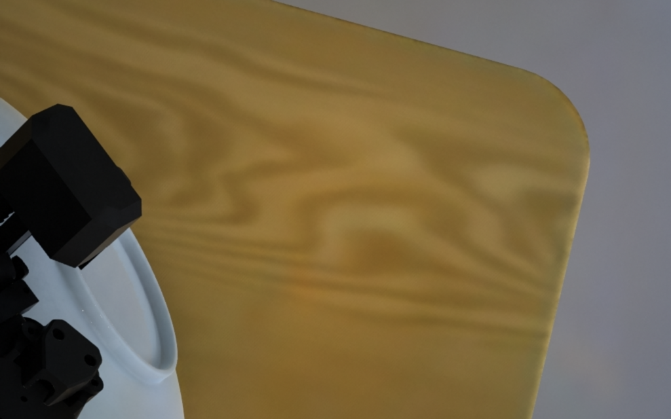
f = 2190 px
Question: Give me the range from the camera to point (72, 110).
[A] 95.0 centimeters [B] 133.1 centimeters
Answer: [A]

Question: How far back from the lens is point (131, 322)?
[A] 189.5 centimeters [B] 321.2 centimeters [C] 111.9 centimeters [D] 66.0 centimeters
Answer: [C]

Question: Point (126, 258) — depth?
[A] 117.3 centimeters [B] 51.9 centimeters [C] 78.0 centimeters
Answer: [A]

